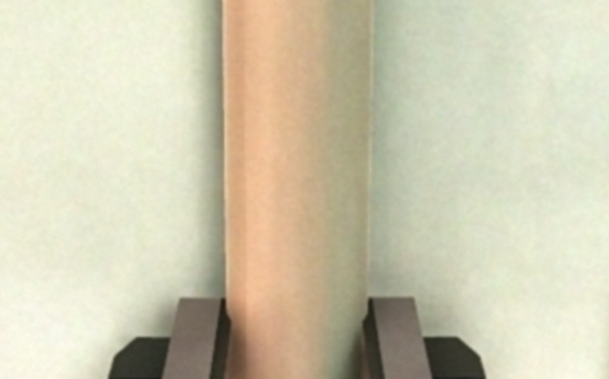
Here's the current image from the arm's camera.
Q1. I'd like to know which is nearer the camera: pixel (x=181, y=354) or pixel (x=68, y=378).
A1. pixel (x=181, y=354)

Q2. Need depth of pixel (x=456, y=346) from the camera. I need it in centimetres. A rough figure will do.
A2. 18 centimetres

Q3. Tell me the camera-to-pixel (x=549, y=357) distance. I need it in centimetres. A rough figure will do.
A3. 19 centimetres

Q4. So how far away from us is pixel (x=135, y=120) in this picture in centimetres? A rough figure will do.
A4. 18 centimetres

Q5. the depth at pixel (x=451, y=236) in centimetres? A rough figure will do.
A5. 18 centimetres

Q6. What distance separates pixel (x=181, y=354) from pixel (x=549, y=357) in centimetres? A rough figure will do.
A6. 5 centimetres

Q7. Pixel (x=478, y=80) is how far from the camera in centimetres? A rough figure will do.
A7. 18 centimetres

